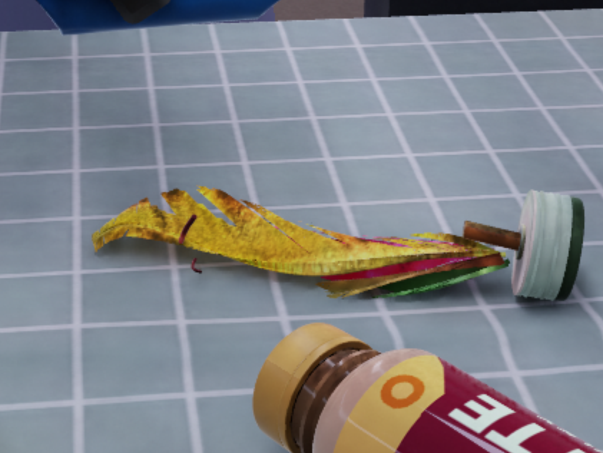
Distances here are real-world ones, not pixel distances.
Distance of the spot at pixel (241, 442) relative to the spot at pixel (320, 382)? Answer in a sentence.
It comes to 5.9cm.
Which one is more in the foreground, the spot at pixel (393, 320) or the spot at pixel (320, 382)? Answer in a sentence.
It looks like the spot at pixel (320, 382) is nearer.
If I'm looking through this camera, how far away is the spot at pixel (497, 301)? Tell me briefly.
Somewhere near 55.7cm.
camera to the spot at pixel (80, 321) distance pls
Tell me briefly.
About 53.5cm from the camera.
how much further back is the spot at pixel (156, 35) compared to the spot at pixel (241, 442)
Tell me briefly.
Roughly 33.4cm farther from the camera.
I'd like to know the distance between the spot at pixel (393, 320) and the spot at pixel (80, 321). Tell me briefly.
Looks like 11.5cm.
